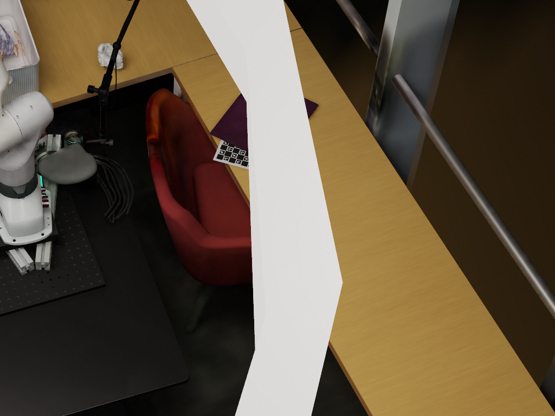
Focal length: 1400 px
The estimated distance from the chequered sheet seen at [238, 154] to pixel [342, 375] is 0.91 metres.
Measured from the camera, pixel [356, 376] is 3.83 metres away.
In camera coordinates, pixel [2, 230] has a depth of 3.91 metres.
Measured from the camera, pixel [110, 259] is 3.99 metres away.
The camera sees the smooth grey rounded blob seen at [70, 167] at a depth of 4.04 metres.
